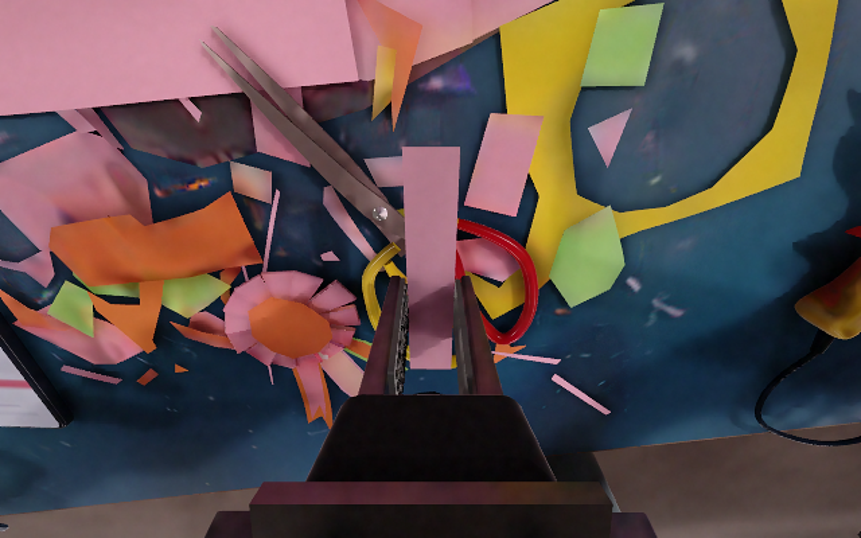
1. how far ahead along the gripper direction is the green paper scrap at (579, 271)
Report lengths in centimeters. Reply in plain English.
For the fingertips to be even with the green paper scrap at (579, 271), the arm must advance 4.9 centimeters.
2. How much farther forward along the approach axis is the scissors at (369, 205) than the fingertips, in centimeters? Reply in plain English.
The forward offset of the scissors at (369, 205) from the gripper's fingertips along the approach axis is 4.6 centimeters.
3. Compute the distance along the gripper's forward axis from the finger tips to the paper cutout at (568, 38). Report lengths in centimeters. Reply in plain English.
The approach depth from the fingertips to the paper cutout at (568, 38) is about 5.9 centimeters.
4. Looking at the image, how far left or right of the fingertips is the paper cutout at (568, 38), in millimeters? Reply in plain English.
With respect to the gripper tips, the lateral displacement of the paper cutout at (568, 38) is 59 millimeters right.
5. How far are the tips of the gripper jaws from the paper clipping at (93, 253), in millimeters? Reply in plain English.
The gap between the jaw tips and the paper clipping at (93, 253) is about 192 millimeters.
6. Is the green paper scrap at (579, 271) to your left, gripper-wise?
nope
